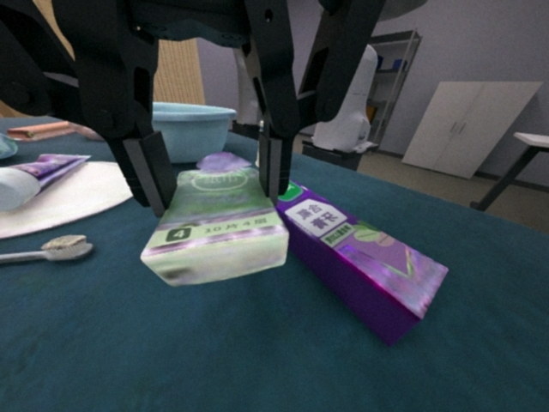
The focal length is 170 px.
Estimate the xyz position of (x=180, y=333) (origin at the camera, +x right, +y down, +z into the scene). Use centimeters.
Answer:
(-5.9, 8.1, 10.5)

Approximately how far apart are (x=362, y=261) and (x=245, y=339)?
0.091 metres

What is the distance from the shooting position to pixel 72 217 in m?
0.183

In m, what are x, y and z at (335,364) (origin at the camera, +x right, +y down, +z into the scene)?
(0.036, 0.093, 0.098)

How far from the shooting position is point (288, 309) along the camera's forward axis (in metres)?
0.121

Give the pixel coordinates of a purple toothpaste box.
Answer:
(340, 255)

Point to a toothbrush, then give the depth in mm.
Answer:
(79, 245), 141 mm

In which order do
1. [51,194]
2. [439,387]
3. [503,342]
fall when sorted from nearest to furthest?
1. [439,387]
2. [503,342]
3. [51,194]

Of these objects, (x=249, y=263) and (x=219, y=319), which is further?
(x=219, y=319)

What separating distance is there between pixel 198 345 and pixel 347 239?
122mm

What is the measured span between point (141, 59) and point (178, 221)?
59mm

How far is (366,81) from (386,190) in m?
0.309

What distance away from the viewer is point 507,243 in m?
0.197

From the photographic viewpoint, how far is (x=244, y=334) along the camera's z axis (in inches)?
4.22

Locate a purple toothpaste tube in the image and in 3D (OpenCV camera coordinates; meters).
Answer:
(45,175), at (-0.264, -0.035, 0.193)

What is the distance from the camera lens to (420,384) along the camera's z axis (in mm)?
93

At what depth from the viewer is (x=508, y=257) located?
6.98 inches

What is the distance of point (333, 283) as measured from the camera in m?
0.130

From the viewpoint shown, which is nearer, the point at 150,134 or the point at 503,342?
the point at 150,134

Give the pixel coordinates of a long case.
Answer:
[56,129]

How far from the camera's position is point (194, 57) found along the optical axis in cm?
129.7
